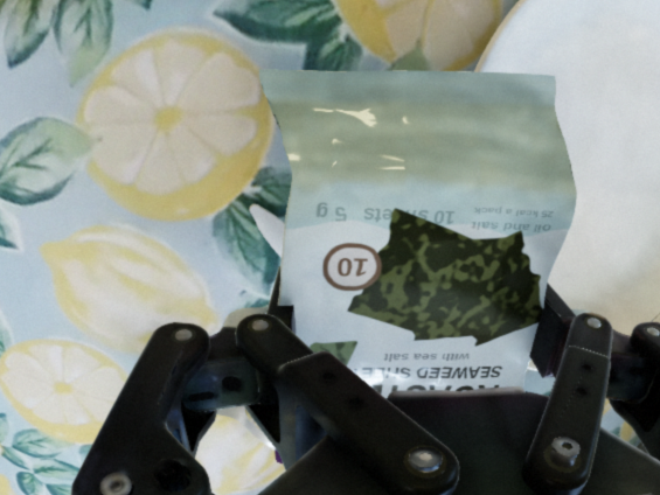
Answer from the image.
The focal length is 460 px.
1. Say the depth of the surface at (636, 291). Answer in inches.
Approximately 9.4 inches.
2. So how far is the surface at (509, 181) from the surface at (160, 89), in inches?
Approximately 5.0 inches.
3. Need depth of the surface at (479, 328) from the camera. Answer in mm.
Approximately 136 millimeters.
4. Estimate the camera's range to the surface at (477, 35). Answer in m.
Approximately 0.175 meters.
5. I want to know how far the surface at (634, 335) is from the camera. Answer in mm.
Approximately 109 millimeters.
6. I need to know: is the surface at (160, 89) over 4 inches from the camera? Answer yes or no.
Yes.
